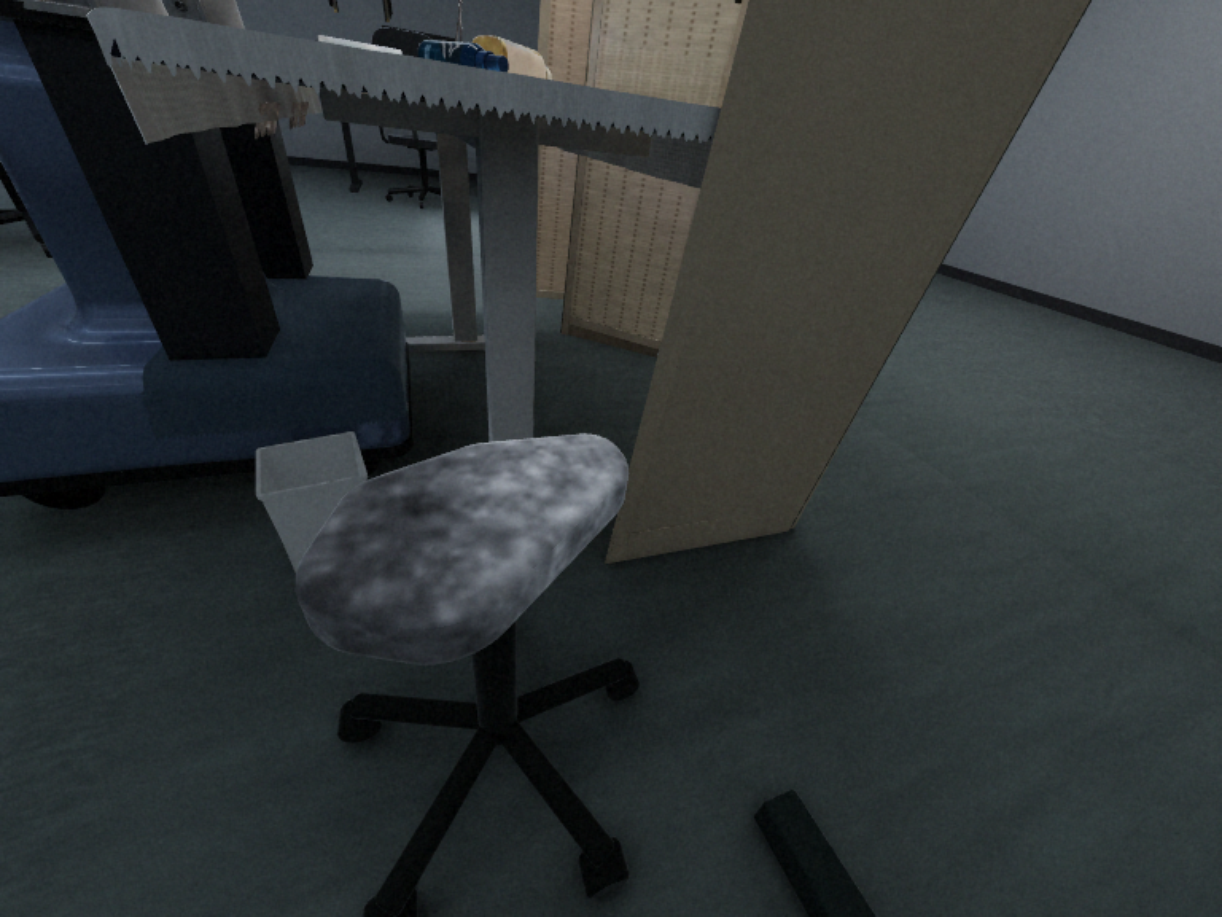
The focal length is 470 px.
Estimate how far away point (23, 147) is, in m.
0.71
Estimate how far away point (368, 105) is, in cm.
56.6
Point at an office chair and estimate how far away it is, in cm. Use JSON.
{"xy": [422, 553], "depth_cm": 31.8}
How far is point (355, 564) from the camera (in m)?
0.30
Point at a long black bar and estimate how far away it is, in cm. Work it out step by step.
Pixel: (777, 814)
Endpoints: (787, 879), (833, 850)
Size in pixels = √((833 − 787)² + (879 − 850)²) = 54 px
Physical size ≈ 6.5 cm
Depth = focal length × physical size ÷ size in pixels = 470 × 6.5 ÷ 54 = 56.6 cm
